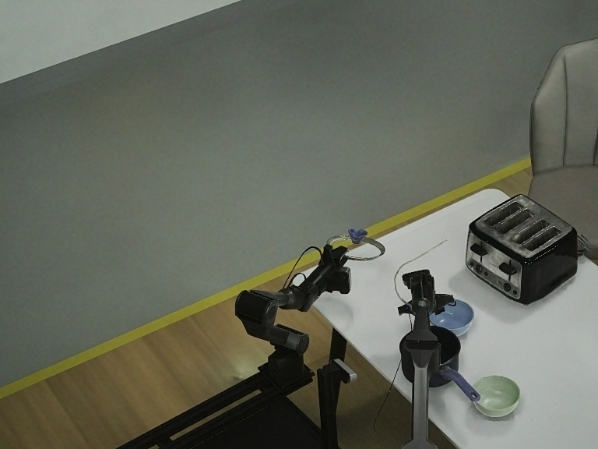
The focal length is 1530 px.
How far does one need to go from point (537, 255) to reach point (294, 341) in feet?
2.462

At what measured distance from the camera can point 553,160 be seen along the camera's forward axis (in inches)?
210.19

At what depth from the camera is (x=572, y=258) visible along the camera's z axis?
443.8 cm

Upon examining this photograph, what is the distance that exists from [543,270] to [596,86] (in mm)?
1132

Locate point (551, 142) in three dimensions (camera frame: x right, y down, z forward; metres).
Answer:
(0.872, -0.284, 5.297)

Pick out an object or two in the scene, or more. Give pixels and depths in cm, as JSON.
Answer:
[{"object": "glass pot lid", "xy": [361, 244], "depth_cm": 433.9}, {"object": "green bowl", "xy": [496, 393], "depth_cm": 413.2}]

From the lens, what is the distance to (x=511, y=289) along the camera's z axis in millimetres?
4408

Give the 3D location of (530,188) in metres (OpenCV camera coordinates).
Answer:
(0.799, -0.125, 5.293)

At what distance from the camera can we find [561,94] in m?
5.236

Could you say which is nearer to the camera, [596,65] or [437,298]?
[437,298]

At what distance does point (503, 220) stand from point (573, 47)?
101.8 centimetres

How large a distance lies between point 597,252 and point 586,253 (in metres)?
0.036

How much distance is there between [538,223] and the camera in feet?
14.615

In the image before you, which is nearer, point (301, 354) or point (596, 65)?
point (301, 354)

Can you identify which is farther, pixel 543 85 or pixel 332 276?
pixel 543 85

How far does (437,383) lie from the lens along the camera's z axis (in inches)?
163.95

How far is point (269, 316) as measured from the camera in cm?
391.2

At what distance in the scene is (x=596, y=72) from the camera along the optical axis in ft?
17.202
